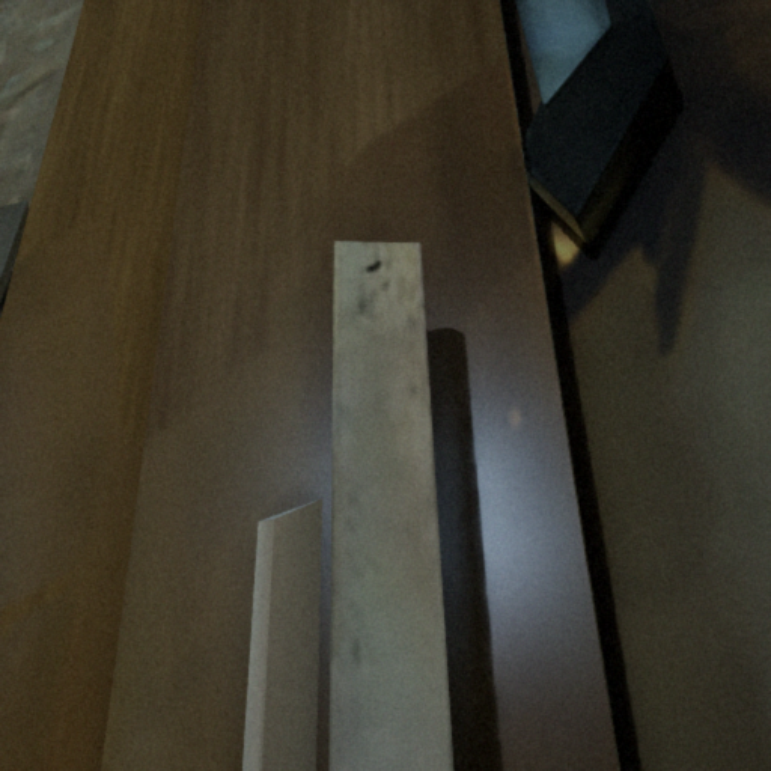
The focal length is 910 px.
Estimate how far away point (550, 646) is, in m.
0.181
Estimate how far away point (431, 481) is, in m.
0.179
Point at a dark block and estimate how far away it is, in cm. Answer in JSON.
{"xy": [628, 97], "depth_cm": 25.3}
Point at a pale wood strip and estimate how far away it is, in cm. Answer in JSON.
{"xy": [378, 423], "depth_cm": 18.6}
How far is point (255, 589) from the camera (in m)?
0.204
